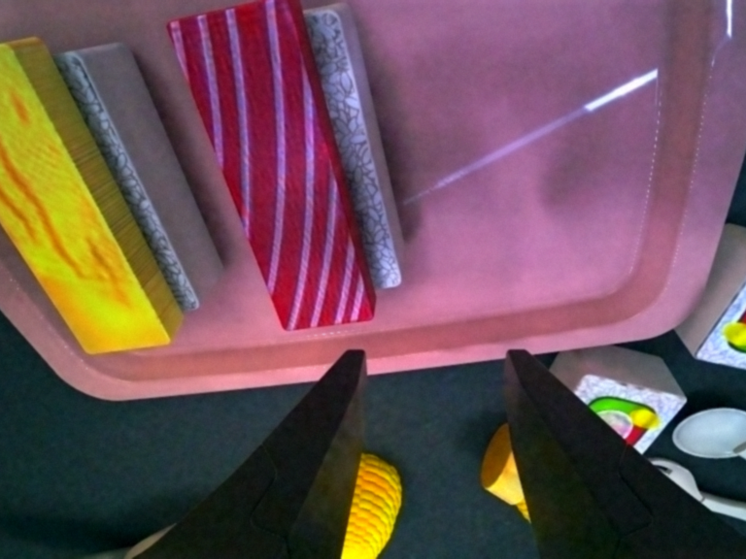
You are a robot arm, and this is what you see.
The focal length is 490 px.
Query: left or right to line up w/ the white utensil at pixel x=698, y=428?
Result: Right.
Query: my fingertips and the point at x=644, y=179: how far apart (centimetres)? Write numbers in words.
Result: Eight centimetres.
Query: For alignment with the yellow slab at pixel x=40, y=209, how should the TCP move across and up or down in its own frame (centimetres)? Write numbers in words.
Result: Nine centimetres to the left / three centimetres up.
